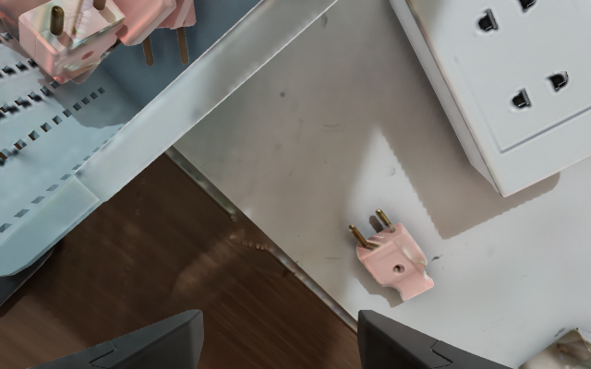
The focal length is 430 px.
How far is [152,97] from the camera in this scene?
0.237 metres

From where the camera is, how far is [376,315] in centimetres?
11.9

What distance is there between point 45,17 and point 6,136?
0.044 meters

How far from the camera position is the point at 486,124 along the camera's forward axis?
195mm

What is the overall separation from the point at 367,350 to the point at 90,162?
85 mm

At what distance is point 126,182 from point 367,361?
77mm

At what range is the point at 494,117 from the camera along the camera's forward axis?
19.4 centimetres

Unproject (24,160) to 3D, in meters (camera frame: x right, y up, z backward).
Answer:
(-0.097, 0.009, -0.153)

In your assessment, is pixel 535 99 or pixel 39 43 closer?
pixel 39 43

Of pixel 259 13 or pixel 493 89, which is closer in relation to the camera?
pixel 259 13

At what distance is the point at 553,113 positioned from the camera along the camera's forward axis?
19.2 centimetres

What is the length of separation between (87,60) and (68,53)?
2.3 centimetres

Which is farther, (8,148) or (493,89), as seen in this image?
(493,89)

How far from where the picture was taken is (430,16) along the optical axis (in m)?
0.179

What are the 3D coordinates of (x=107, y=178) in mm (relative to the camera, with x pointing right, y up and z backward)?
(-46, 1, -104)

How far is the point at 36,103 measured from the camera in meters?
0.176

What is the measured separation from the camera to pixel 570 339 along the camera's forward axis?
0.282 meters
